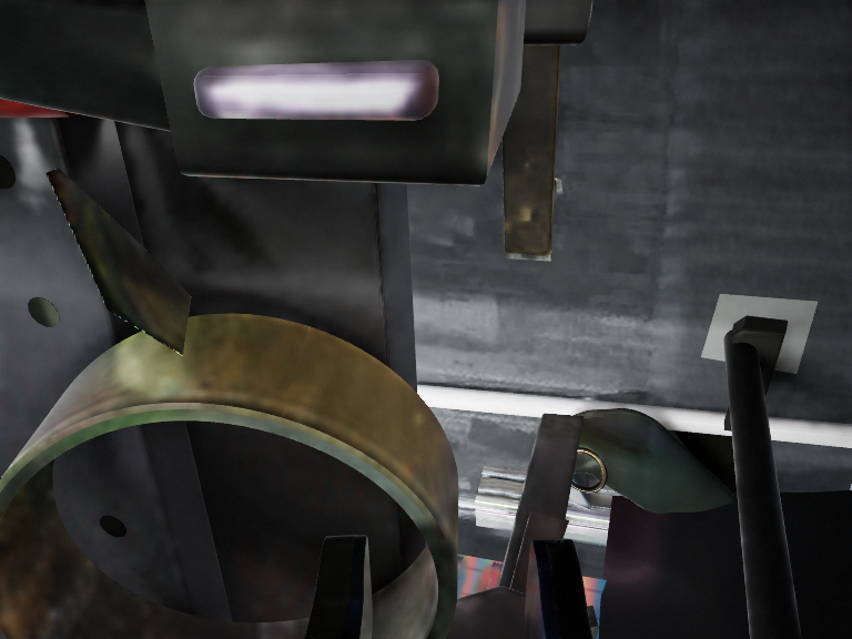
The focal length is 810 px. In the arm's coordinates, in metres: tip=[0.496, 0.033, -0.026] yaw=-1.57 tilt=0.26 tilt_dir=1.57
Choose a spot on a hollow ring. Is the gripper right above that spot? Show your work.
Hollow ring: at (393, 438)
Spot straight below the gripper: (457, 538)
Offset right in the image: about -0.010 m
Offset up in the image: about 0.026 m
Image right, in the arm's axes = (cos(yaw), sin(yaw)) = (cos(-1.57), sin(-1.57)) = (0.001, -1.000)
Image up, in the arm's axes = (-sin(yaw), cos(yaw)) = (1.000, 0.001)
Move = offset right * image right + offset up * image up = -0.010 * (0.001, -1.000) + 0.026 * (1.000, 0.001) = (0.026, 0.010) m
New position = tip + move = (0.496, 0.033) + (0.026, 0.010) = (0.522, 0.043) m
Length of the move = sqrt(0.026^2 + 0.010^2) = 0.028 m
Lined up (within 0.02 m)? 0.028 >= 0.02, so no
